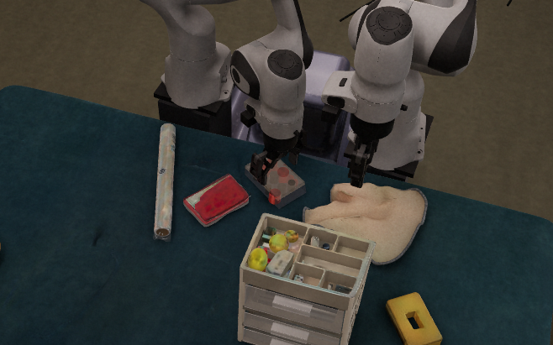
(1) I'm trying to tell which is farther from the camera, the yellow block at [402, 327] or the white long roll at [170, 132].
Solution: the white long roll
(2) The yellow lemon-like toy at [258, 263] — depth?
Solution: 1.28 m
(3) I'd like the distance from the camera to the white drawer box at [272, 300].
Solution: 1.32 m
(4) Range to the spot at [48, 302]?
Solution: 1.50 m
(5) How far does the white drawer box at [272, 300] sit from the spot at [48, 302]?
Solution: 0.48 m
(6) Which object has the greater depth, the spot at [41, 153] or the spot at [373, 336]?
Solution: the spot at [41, 153]
